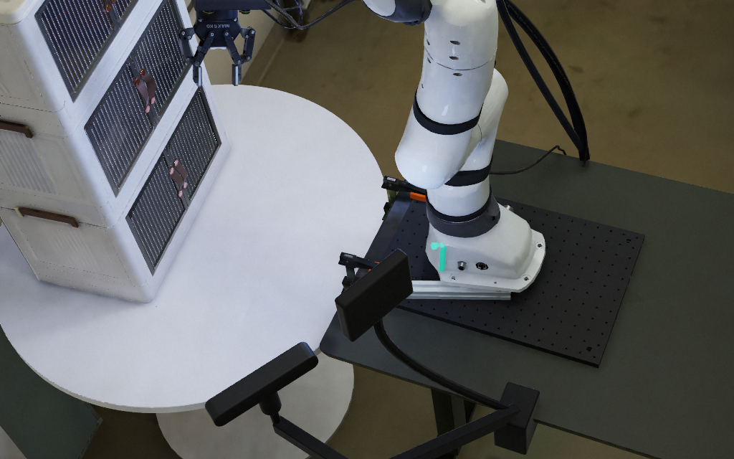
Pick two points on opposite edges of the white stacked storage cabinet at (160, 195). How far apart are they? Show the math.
Physical size ≈ 53.7 cm
Edge pixels: (38, 280), (231, 147)
Apparent size = √((231 - 38)² + (280 - 147)²) = 234 px
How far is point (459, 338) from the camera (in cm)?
201.8
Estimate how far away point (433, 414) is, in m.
2.945
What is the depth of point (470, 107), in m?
1.701
